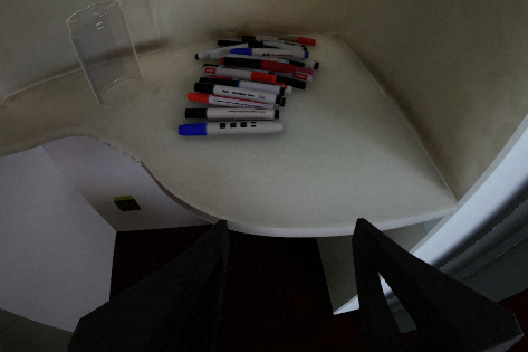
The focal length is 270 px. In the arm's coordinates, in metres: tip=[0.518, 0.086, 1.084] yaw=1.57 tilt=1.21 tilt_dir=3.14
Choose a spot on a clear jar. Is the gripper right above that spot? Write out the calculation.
Clear jar: pixel (103, 34)
Spot straight below the gripper: (275, 338)
Gap right in the image ≈ -0.269 m
Gap up in the image ≈ 0.296 m
Image right, in the arm's axes = (cos(yaw), sin(yaw)) = (cos(1.57), sin(1.57)) = (0.001, 1.000)
Image up, in the arm's axes = (-sin(yaw), cos(yaw)) = (-1.000, 0.001)
Move = gap right × image right + gap up × image up = -0.269 × (0.001, 1.000) + 0.296 × (-1.000, 0.001) = (-0.296, -0.269) m
Target = tip + move = (0.518, 0.086) + (-0.296, -0.269) = (0.222, -0.183) m
Length of the move = √((-0.296)² + (-0.269)²) = 0.400 m
Lined up (within 0.02 m)? 0.400 ≥ 0.02, so no
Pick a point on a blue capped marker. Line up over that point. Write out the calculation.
Blue capped marker: pixel (257, 124)
Spot straight below the gripper: (275, 338)
Gap right in the image ≈ -0.035 m
Gap up in the image ≈ 0.217 m
Image right, in the arm's axes = (cos(yaw), sin(yaw)) = (cos(1.57), sin(1.57)) = (0.001, 1.000)
Image up, in the arm's axes = (-sin(yaw), cos(yaw)) = (-1.000, 0.001)
Move = gap right × image right + gap up × image up = -0.035 × (0.001, 1.000) + 0.217 × (-1.000, 0.001) = (-0.217, -0.035) m
Target = tip + move = (0.518, 0.086) + (-0.217, -0.035) = (0.301, 0.051) m
Length of the move = √((-0.217)² + (-0.035)²) = 0.220 m
Already lined up (within 0.02 m)? 0.220 ≥ 0.02, so no
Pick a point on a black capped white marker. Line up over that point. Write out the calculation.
Black capped white marker: pixel (262, 112)
Spot straight below the gripper: (275, 338)
Gap right in the image ≈ -0.029 m
Gap up in the image ≈ 0.245 m
Image right, in the arm's axes = (cos(yaw), sin(yaw)) = (cos(1.57), sin(1.57)) = (0.001, 1.000)
Image up, in the arm's axes = (-sin(yaw), cos(yaw)) = (-1.000, 0.001)
Move = gap right × image right + gap up × image up = -0.029 × (0.001, 1.000) + 0.245 × (-1.000, 0.001) = (-0.245, -0.029) m
Target = tip + move = (0.518, 0.086) + (-0.245, -0.029) = (0.273, 0.057) m
Length of the move = √((-0.245)² + (-0.029)²) = 0.247 m
Already lined up (within 0.02 m)? 0.247 ≥ 0.02, so no
